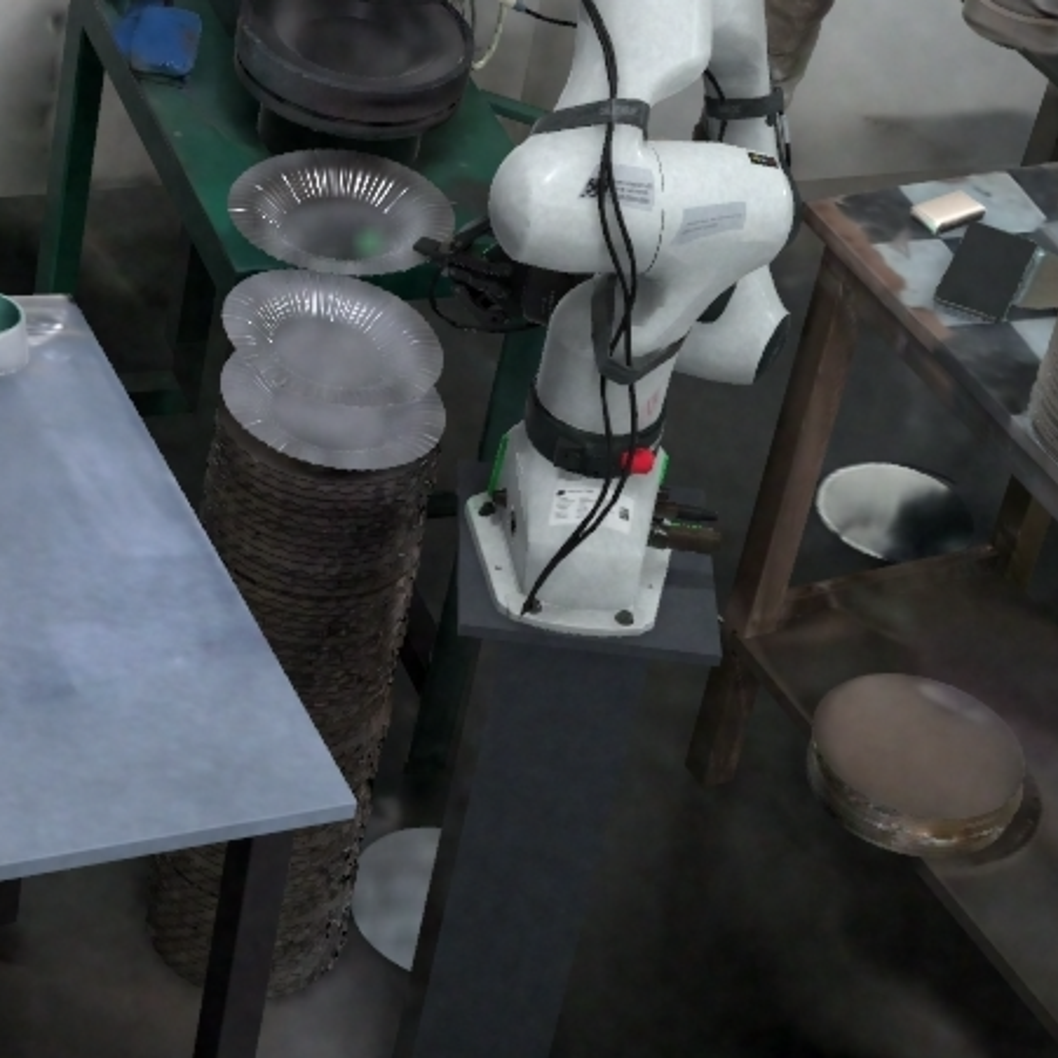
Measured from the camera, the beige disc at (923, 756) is 3.56 meters away.
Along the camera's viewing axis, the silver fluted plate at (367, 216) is 3.23 meters out.
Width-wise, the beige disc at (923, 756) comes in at 0.23 meters.
